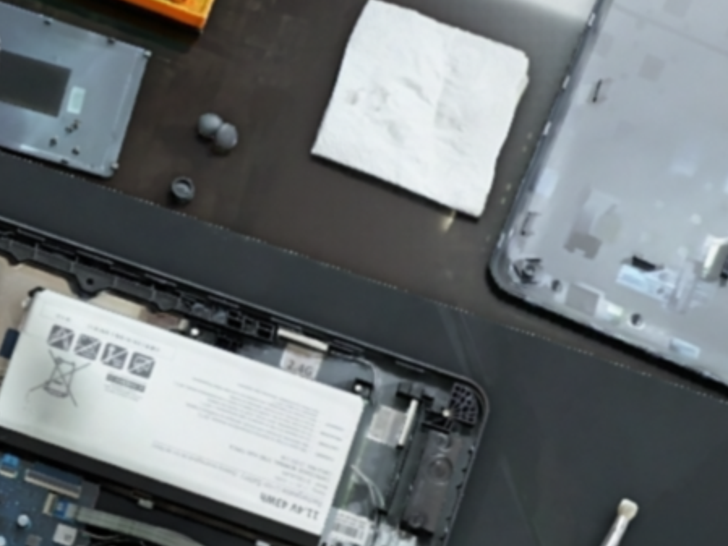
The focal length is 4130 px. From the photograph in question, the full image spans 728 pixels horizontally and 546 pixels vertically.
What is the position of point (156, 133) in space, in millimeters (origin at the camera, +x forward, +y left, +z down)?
(2260, 113, -76)

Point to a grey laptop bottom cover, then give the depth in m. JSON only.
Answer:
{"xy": [725, 140], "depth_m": 2.313}

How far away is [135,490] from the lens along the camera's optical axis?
7.079ft

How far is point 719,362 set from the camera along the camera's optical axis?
88.94 inches

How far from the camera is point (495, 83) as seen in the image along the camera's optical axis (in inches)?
90.51

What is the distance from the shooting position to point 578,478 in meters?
2.216

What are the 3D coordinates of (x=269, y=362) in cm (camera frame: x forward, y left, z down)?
(220.5, 5.0, 4.8)

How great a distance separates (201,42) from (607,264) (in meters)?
0.255

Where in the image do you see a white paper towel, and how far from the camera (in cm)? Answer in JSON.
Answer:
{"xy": [409, 109], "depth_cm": 228.3}

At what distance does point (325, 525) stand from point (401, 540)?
0.041m

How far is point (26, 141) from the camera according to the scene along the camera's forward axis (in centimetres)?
224.2

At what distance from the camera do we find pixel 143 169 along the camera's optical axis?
2250 mm

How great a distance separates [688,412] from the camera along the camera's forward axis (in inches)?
88.25

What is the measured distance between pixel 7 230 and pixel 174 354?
114 millimetres

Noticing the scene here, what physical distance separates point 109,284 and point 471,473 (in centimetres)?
21.8

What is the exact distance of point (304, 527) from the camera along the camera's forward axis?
7.095 feet
